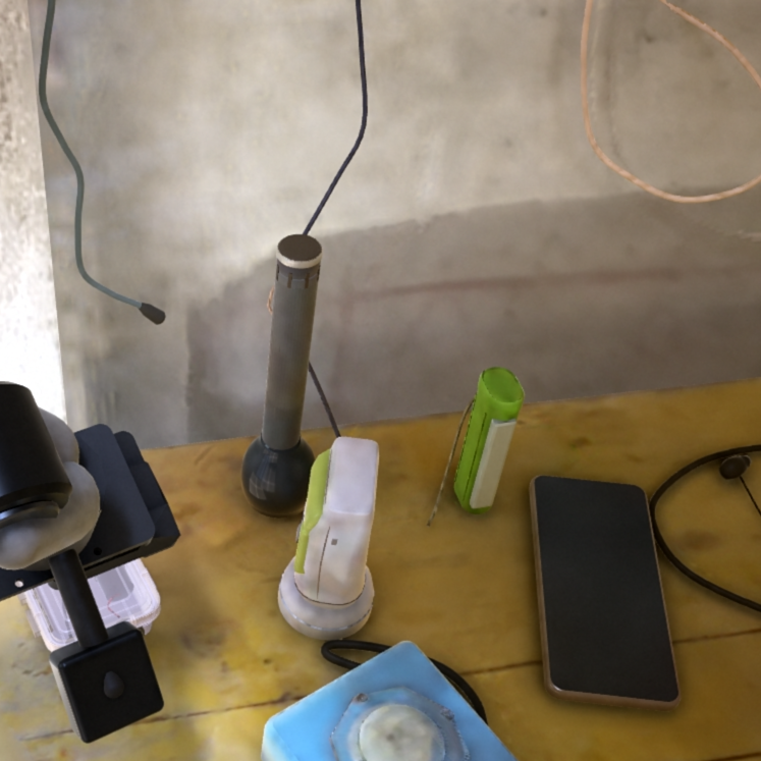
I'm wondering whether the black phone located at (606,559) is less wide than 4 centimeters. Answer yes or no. No
